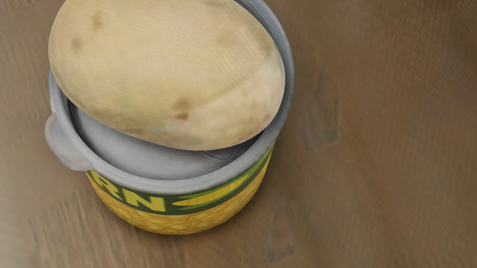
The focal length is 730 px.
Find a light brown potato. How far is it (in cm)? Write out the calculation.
Position in the image: (133, 39)
Opposite edges: (50, 67), (284, 67)
Span in pixels = 284 − 50 = 234 px
True span ≈ 5.7 cm
Depth = focal length × true span ÷ span in pixels = 730 × 5.7 ÷ 234 = 17.8 cm
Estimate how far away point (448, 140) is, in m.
0.248
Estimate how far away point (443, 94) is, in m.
0.251
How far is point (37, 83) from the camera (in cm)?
25.9
